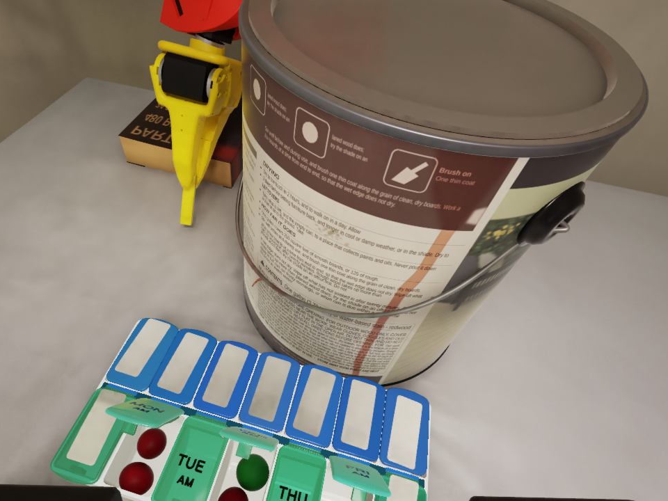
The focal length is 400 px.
Question: How far away does the red ball at (x=141, y=479) sit from the point where this was shot? A rough figure will do.
Answer: 20 cm.

Question: Which object has the greater depth, point (x=259, y=24) or point (x=56, y=252)?
Answer: Point (x=56, y=252).

Question: Of point (x=594, y=225) and point (x=511, y=369), is the latter farther from the camera?
Answer: No.

Question: Tell me how far into the scene point (x=268, y=213) sits, measured from the camera. A rough figure will do.
Answer: 19 cm.

Question: If I drew a straight line from the red ball at (x=141, y=479) to point (x=319, y=52), how long would it be? A rough figure will do.
Answer: 22 cm.

